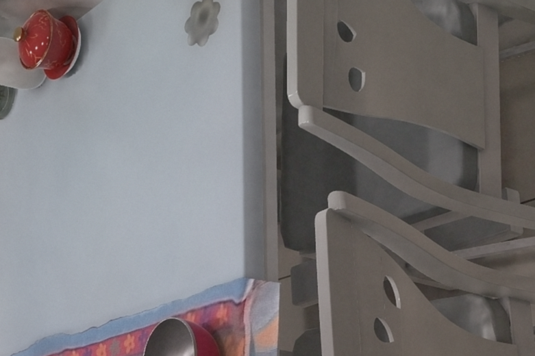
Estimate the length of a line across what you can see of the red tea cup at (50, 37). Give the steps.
Physical size: about 9.0 cm
Edges: (42, 68), (56, 19)
Size in pixels = sqrt((56 - 42)^2 + (68 - 19)^2) = 51 px
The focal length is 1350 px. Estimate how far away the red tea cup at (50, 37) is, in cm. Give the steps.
Distance from the camera = focal length * physical size / size in pixels = 1350 * 9.0 / 51 = 238.2 cm
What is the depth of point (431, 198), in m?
1.996
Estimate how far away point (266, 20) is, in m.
2.167
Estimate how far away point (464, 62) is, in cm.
208.6
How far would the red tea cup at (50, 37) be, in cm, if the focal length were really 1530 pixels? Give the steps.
Distance from the camera = focal length * physical size / size in pixels = 1530 * 9.0 / 51 = 270.0 cm
